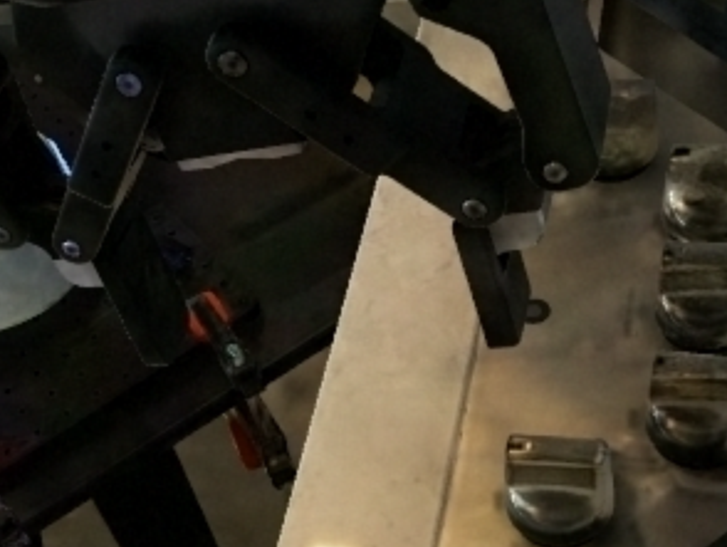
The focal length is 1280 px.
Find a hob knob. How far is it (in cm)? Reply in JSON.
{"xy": [683, 402], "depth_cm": 53.0}
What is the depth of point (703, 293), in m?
0.56
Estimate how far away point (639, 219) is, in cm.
64.0
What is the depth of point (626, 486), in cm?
54.8
